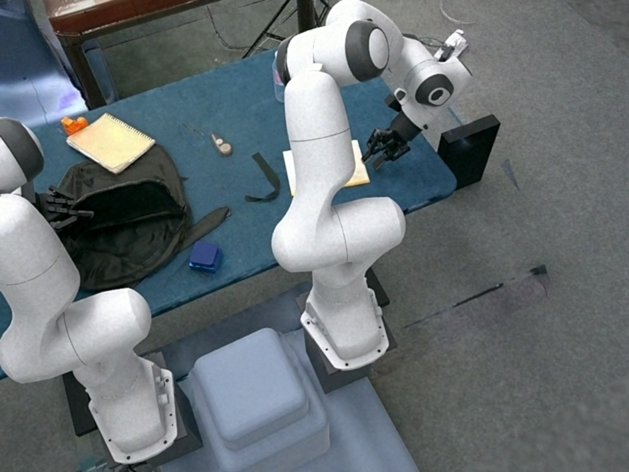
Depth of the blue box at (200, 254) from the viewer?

Its depth is about 5 feet.

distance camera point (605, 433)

The depth is 7 feet.

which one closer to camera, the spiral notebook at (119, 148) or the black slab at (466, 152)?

It looks like the spiral notebook is nearer.

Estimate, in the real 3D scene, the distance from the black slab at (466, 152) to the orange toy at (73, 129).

Close to 5 feet.

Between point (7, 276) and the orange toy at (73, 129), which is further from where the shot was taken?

It would be the orange toy at (73, 129).

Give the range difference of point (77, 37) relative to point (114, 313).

4 feet more distance.

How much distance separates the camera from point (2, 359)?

Point (2, 359) sits about 3 feet away.

